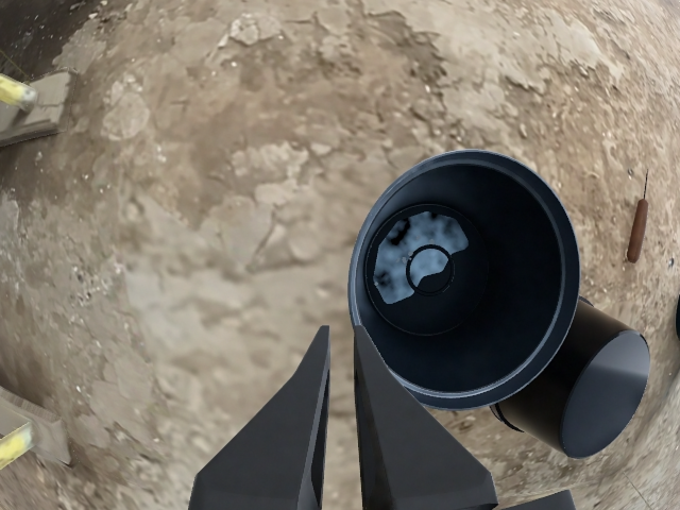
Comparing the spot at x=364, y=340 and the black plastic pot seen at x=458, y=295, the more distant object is the black plastic pot seen at x=458, y=295.
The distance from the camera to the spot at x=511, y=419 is 23.4 cm.
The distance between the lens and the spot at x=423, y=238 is 24.9 cm.
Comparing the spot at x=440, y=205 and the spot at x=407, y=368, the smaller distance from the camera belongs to the spot at x=407, y=368.
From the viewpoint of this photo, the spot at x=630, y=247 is 25.6 cm away.
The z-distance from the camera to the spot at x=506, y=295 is 22.9 cm.
